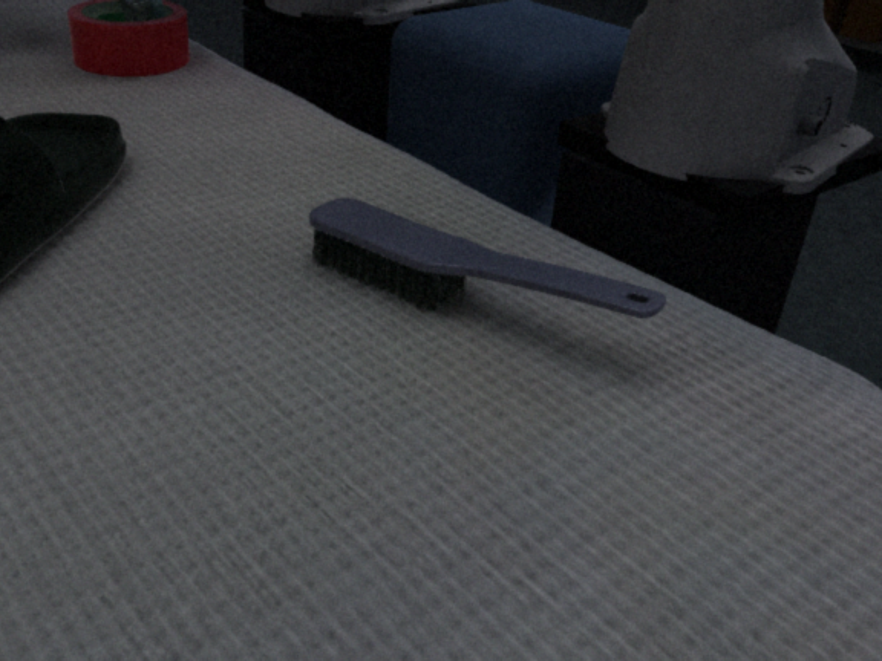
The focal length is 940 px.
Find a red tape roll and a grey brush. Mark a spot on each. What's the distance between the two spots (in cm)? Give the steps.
Red tape roll: pixel (111, 45), depth ≈ 80.8 cm
Grey brush: pixel (337, 222), depth ≈ 52.6 cm
Gap across the image ≈ 28.2 cm
Depth gap = 80.8 - 52.6 = 28.2 cm
Distance = sqrt(gap across the image^2 + depth gap^2) = sqrt(28.2^2 + 28.2^2) = 39.9 cm
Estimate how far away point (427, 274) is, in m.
0.501
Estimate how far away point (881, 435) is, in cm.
43.5
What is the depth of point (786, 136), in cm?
64.1
